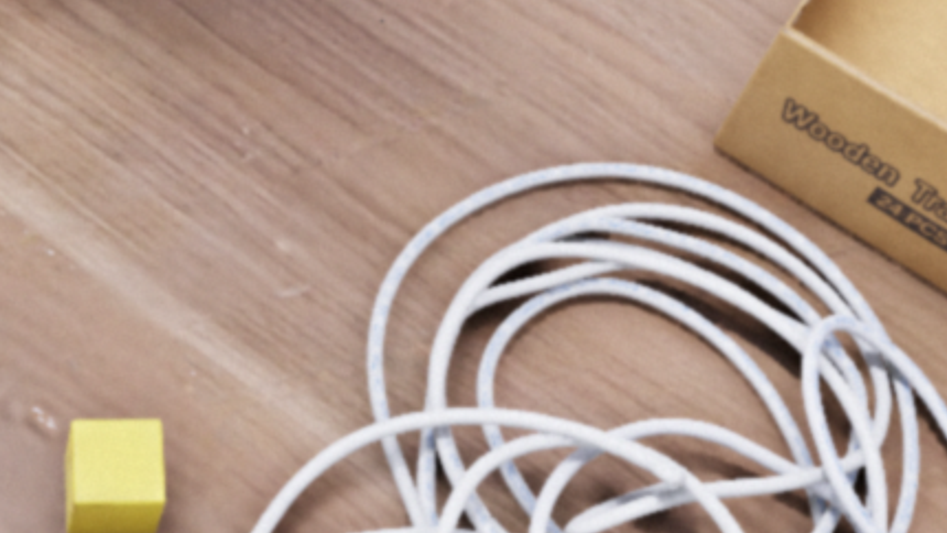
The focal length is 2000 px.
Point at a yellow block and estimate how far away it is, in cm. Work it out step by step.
Location: (115, 457)
Edge pixels: (66, 479), (164, 479)
Size in pixels = 164 - 66 = 98 px
Physical size ≈ 2.7 cm
Depth = focal length * physical size / size in pixels = 2000 * 2.7 / 98 = 55.1 cm
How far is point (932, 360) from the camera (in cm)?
65.1
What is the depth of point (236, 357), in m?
0.600
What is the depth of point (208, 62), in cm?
65.4
